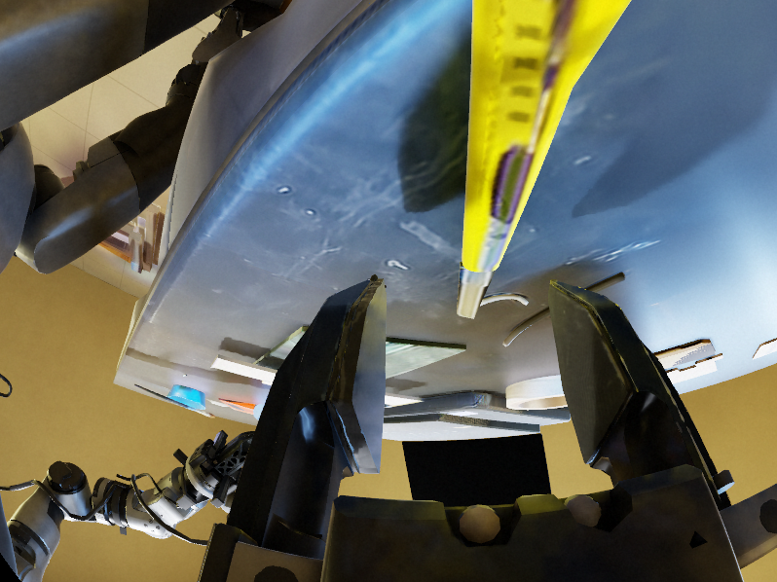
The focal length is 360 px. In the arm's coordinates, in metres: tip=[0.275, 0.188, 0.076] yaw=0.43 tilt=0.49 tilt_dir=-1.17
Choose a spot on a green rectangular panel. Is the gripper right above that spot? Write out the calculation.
Green rectangular panel: at (431, 352)
Where the gripper would land: (464, 243)
Error right in the image ≈ -0.012 m
Error up in the image ≈ -0.131 m
Image right, in the arm's axes = (cos(yaw), sin(yaw)) = (cos(0.43), sin(0.43)) = (0.909, 0.417)
Image up, in the arm's axes = (-sin(yaw), cos(yaw)) = (-0.417, 0.909)
Move = error right × image right + error up × image up = -0.012 × (0.909, 0.417) + (-0.131) × (-0.417, 0.909) = (0.044, -0.124) m
Goal = tip + move = (0.275, 0.188) + (0.044, -0.124) = (0.319, 0.064) m
Length of the move = √(0.044² + (-0.124)²) = 0.132 m
Lined up (within 0.02 m)? 0.132 ≥ 0.02, so no
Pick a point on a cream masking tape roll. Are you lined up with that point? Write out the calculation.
Cream masking tape roll: at (526, 393)
Where the gripper would land: (464, 243)
Error right in the image ≈ 0.074 m
Error up in the image ≈ -0.237 m
Image right, in the arm's axes = (cos(yaw), sin(yaw)) = (cos(0.43), sin(0.43)) = (0.909, 0.417)
Image up, in the arm's axes = (-sin(yaw), cos(yaw)) = (-0.417, 0.909)
Move = error right × image right + error up × image up = 0.074 × (0.909, 0.417) + (-0.237) × (-0.417, 0.909) = (0.166, -0.185) m
Goal = tip + move = (0.275, 0.188) + (0.166, -0.185) = (0.441, 0.003) m
Length of the move = √(0.166² + (-0.185)²) = 0.249 m
Lined up (within 0.02 m)? 0.249 ≥ 0.02, so no
